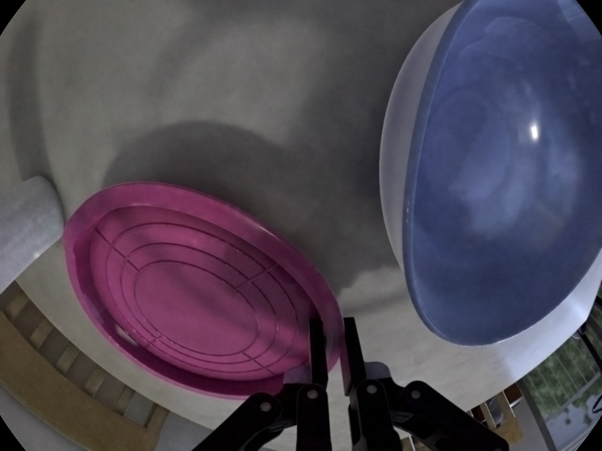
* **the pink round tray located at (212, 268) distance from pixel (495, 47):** 179 millimeters
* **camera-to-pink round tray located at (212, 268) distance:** 114 millimeters
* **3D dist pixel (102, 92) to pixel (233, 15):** 89 millimeters
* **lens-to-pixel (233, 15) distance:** 85 millimeters
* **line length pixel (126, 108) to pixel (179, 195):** 82 millimeters
